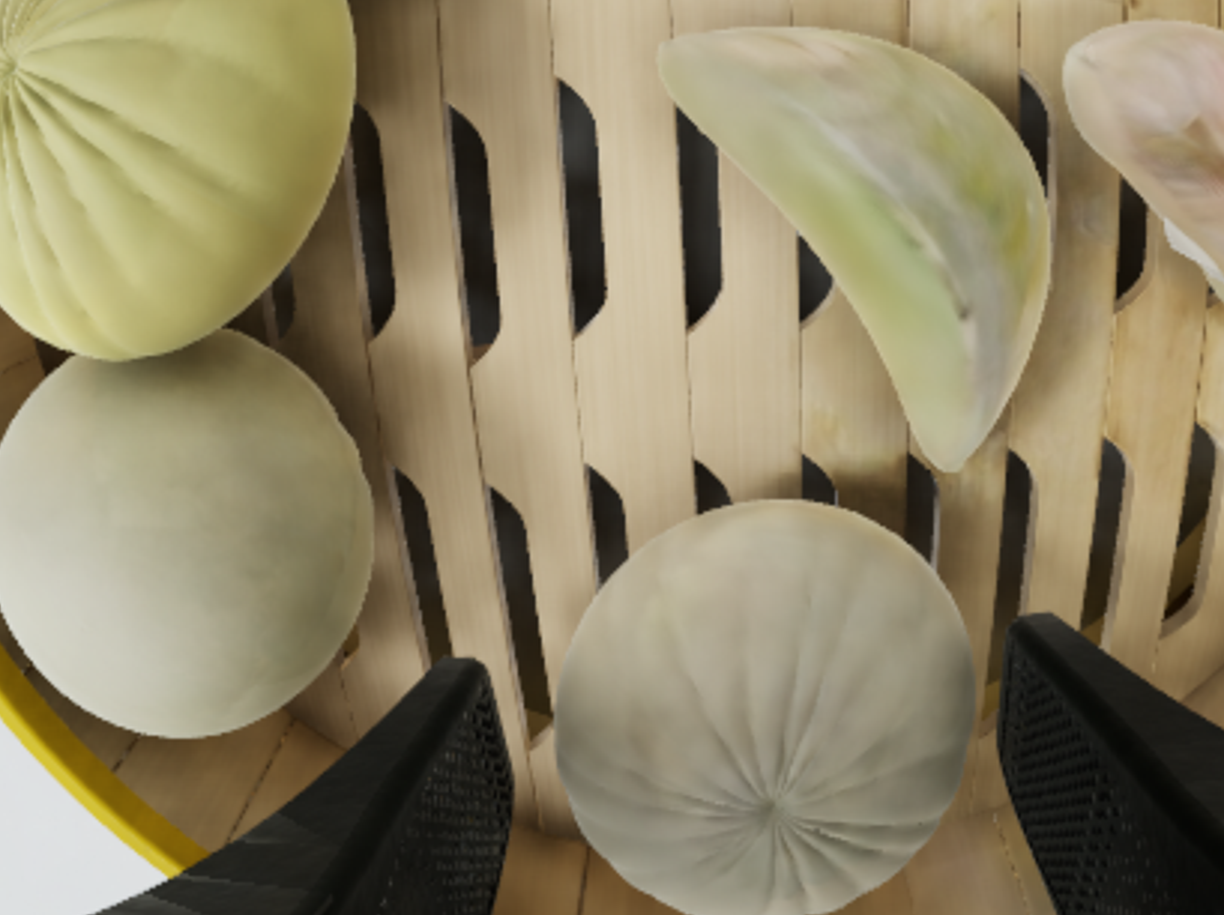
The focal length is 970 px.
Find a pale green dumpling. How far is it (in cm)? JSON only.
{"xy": [938, 315], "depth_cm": 9.4}
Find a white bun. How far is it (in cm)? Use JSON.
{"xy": [734, 719], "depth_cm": 9.4}
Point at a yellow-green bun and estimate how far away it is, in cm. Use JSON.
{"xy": [136, 85], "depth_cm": 7.1}
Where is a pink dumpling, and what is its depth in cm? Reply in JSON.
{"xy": [1138, 76], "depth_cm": 8.9}
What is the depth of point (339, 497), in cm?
10.4
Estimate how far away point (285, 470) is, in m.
0.097
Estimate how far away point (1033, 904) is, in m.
0.128
